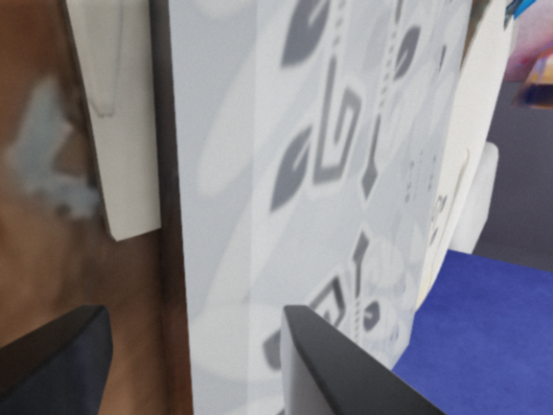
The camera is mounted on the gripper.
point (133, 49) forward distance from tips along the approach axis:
2.0 in
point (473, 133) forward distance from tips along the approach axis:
12.9 in
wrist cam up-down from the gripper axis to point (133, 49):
up by 1.9 in
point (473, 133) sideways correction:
right by 8.7 in
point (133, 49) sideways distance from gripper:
left by 0.7 in
